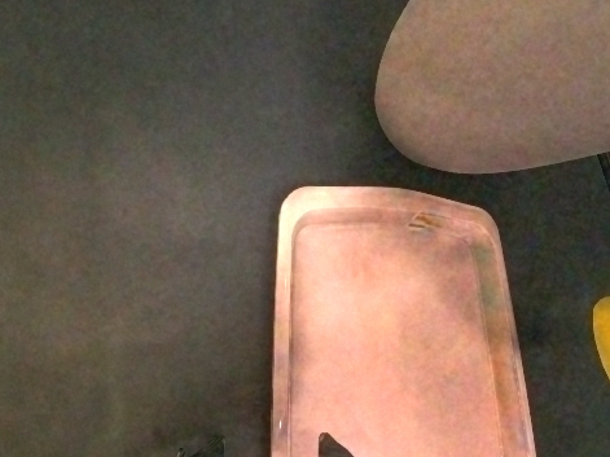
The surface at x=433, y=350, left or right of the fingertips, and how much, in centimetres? Right: 8.9 cm.
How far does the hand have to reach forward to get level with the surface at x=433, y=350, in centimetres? Around 5.2 cm.
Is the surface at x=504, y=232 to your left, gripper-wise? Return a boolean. False
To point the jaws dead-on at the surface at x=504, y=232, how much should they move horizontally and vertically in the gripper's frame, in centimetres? Right: 16.4 cm, then up: 6.2 cm.
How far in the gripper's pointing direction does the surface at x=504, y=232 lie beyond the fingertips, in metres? Around 0.100 m.
